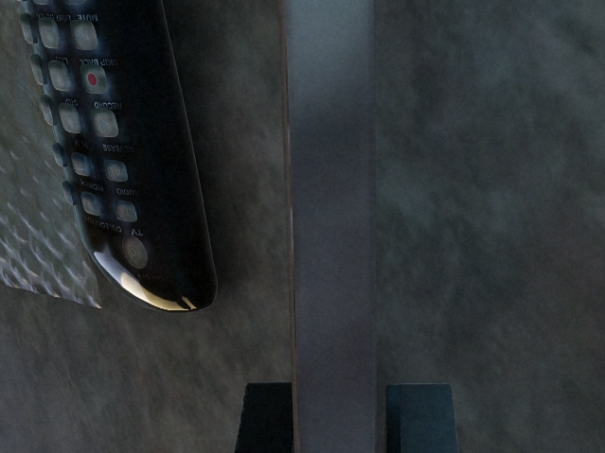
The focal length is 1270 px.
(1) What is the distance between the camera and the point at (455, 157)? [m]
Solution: 0.225
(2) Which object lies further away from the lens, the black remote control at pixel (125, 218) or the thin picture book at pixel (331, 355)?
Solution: black remote control
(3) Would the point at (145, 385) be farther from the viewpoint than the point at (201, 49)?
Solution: yes
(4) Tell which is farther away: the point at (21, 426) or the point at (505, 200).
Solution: point at (21, 426)
